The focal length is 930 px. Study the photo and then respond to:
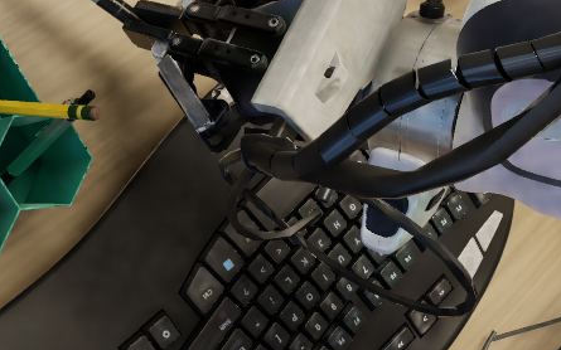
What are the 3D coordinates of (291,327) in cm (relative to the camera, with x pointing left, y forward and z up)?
(-0.8, 64.7, -10.6)

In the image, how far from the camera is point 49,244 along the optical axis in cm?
60.4

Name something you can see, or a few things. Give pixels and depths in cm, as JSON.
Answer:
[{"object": "pen", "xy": [58, 126], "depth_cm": 51.6}]

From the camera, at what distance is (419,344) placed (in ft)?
2.297

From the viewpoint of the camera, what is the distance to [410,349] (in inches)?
27.40

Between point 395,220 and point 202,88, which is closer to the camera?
point 395,220

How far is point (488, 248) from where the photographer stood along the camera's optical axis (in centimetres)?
74.5

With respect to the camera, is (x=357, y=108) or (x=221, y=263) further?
(x=221, y=263)

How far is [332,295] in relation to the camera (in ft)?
2.181

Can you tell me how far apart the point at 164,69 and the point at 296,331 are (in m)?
0.216

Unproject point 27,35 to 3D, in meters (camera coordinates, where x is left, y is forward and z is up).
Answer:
(0.164, 0.599, 0.090)

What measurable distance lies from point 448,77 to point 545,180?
108 mm

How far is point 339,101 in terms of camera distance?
43.6cm

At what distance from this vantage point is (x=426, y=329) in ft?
2.305

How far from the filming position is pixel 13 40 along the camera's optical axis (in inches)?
23.37

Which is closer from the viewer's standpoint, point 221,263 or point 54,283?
point 54,283

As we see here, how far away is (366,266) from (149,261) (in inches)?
6.46

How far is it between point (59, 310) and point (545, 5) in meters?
0.362
